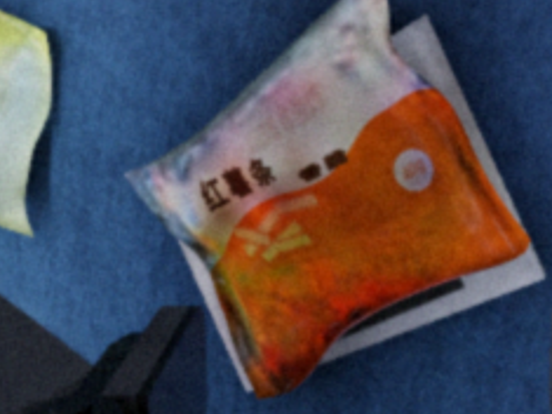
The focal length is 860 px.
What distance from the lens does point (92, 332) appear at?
39.7 centimetres

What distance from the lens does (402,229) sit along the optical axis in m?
0.271

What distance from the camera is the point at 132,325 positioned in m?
0.380

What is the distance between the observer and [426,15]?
265 mm

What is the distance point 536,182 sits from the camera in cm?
25.7

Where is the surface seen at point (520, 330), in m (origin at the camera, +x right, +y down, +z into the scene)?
(0.079, 0.040, 0.271)

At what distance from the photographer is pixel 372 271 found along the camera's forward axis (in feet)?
0.926

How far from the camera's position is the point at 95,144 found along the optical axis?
37.0 centimetres

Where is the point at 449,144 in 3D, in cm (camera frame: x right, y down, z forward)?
(5.4, -1.9, 26.1)

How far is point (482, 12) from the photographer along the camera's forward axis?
0.256 m

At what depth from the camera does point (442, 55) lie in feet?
0.867

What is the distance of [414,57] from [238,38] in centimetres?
7.3

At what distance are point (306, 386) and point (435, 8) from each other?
15.1cm

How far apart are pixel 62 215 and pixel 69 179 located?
0.059ft

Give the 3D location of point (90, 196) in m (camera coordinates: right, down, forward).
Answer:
(-0.079, -0.005, 0.378)
